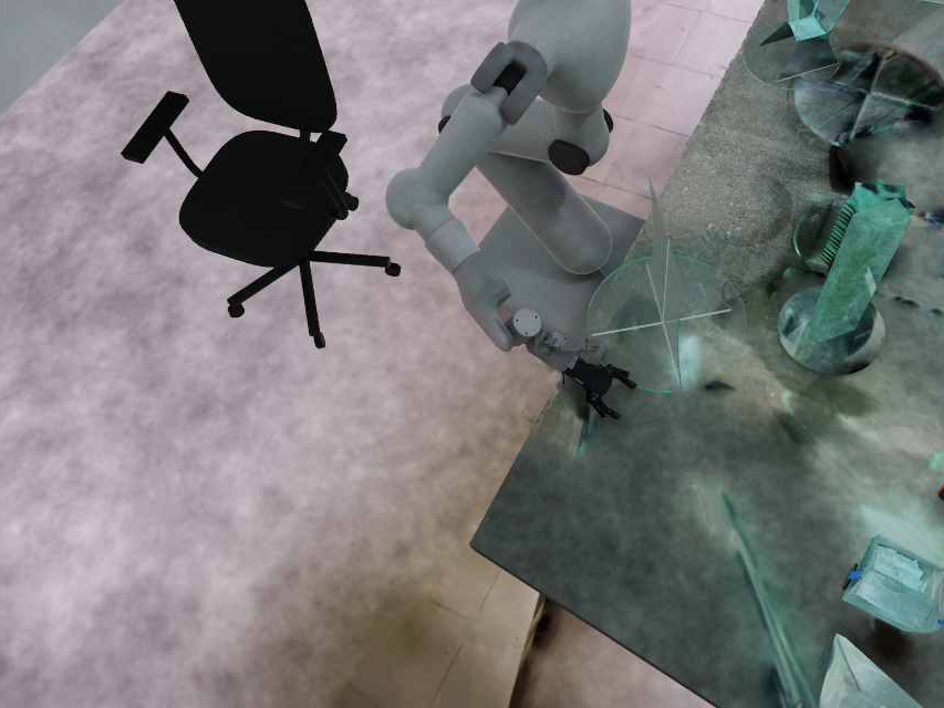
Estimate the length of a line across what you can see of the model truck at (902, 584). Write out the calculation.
Real size ~ 12.8 cm
Edge pixels: (885, 621), (918, 554)
Size in the image = sqrt((918 - 885)**2 + (621 - 554)**2) = 75 px
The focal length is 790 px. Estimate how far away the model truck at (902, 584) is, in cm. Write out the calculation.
Distance = focal length * real size / size in the image = 790 * 12.8 / 75 = 134.8 cm
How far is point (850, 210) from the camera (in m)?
1.529
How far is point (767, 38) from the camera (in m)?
1.965
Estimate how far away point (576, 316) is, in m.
2.335
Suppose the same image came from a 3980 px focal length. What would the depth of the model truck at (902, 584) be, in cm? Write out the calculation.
Distance = focal length * real size / size in the image = 3980 * 12.8 / 75 = 679.3 cm
